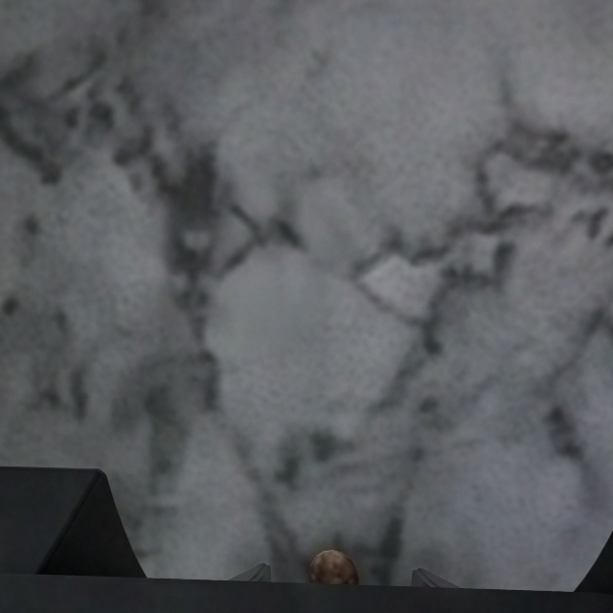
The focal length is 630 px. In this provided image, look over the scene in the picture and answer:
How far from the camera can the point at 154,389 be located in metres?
0.152

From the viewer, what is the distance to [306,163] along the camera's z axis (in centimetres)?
14.4

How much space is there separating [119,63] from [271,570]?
0.126m

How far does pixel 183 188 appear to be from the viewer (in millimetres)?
146

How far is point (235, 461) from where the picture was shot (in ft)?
0.502

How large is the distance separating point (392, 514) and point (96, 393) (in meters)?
0.078

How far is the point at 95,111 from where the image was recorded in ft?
0.475

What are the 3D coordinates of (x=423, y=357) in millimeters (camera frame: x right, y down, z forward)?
(28, 12, 148)

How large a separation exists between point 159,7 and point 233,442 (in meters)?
0.102

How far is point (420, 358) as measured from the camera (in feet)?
0.485

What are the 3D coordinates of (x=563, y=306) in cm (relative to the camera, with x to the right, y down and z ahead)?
(5.9, 0.0, 14.5)

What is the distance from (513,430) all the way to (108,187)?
4.38 inches

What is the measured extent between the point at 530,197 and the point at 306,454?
8.0 cm

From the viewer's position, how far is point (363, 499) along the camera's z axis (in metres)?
0.153

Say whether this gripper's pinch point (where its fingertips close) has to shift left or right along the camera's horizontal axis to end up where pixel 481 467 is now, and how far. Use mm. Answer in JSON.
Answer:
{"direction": "right", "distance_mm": 34}

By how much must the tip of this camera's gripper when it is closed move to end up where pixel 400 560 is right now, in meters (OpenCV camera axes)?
(0.015, -0.004, 0.001)

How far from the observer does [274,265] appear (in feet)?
0.482

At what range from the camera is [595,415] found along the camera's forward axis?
147mm

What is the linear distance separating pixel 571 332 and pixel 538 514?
0.045 m

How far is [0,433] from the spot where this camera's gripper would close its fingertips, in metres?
0.091

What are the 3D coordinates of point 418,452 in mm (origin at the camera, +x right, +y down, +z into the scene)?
(27, 35, 151)
